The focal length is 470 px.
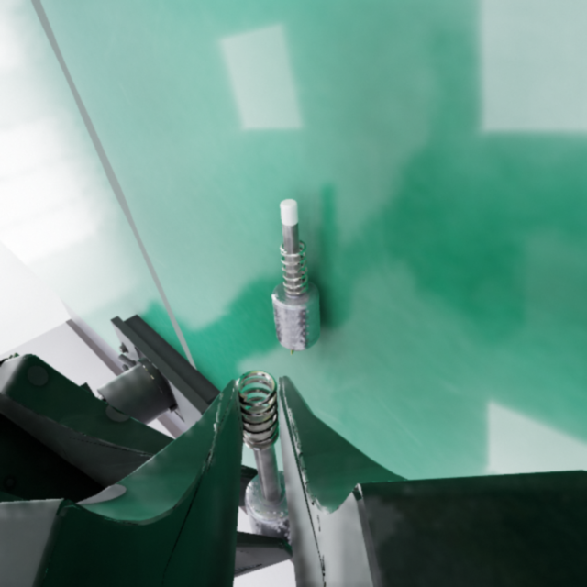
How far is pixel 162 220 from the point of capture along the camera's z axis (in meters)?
0.361

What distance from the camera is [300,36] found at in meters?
0.168

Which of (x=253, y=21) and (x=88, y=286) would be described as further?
(x=88, y=286)

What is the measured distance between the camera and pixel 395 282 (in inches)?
7.59

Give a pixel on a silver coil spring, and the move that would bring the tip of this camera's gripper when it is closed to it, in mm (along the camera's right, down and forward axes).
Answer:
(256, 403), offset (0, 7, -8)

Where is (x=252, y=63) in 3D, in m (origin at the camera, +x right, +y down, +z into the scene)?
(-0.017, -0.096, 0.195)

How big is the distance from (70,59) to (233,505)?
0.357m

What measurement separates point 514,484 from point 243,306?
29.5 cm

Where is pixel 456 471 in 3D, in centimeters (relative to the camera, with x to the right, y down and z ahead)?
(7.8, 8.5, 22.4)

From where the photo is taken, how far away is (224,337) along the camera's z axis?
1.255ft

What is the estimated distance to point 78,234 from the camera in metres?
0.622

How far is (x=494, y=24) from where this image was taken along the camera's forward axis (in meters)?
0.118

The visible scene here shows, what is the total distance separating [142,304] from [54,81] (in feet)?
0.786

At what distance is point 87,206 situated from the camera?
516 mm

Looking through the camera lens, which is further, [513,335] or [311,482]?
[513,335]

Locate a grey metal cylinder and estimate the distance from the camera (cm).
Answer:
[293, 317], 22.9 cm

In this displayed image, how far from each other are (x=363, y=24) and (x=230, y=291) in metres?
0.209

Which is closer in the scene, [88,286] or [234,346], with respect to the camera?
[234,346]

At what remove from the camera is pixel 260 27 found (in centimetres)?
18.2
